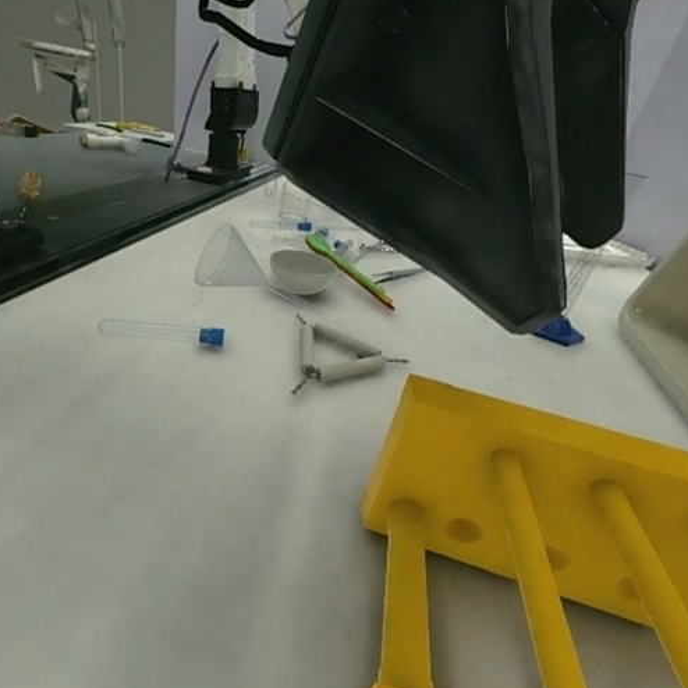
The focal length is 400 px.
**How far is the clear plastic funnel @ (224,269) located from the round dish @ (315,269)?**
About 111 millimetres.

**How far away from the viewer does the blue capped clear tube @ (173,332) sit?**
About 262 millimetres.

**For the round dish @ (315,269) and the clay triangle @ (337,339), whose distance to the camera is larger?**
The round dish.

**depth check: point (375,439) vs point (527,319), which is farther**
Point (375,439).

